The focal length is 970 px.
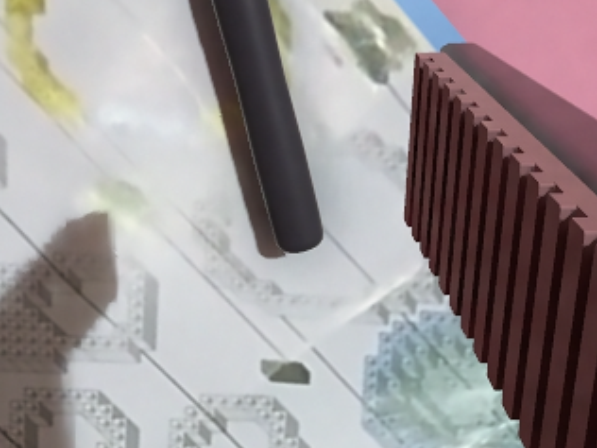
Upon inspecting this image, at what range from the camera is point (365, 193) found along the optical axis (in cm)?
20.6

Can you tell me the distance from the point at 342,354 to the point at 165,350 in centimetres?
3.9

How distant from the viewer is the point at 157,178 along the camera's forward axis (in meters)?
0.200

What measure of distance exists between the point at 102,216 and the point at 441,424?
0.089 m

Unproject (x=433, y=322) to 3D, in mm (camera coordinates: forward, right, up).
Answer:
(216, 29, -21)

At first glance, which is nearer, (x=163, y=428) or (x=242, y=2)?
(x=242, y=2)

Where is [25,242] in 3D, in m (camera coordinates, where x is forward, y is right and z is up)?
(0.202, -0.058, -0.004)

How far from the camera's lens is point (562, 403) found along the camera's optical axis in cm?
6.6

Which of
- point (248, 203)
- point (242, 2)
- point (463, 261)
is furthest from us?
point (248, 203)

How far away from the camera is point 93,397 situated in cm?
21.5

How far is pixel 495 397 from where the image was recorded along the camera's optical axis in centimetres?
22.3

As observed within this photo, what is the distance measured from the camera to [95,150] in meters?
0.197

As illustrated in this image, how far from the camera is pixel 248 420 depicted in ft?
0.721

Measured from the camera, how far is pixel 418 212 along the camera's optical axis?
4.12 inches

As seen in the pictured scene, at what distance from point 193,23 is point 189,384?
0.080 metres

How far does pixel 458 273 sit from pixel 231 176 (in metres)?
0.116

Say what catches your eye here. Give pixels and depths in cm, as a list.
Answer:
- small black hammer (242, 8): 18.1 cm
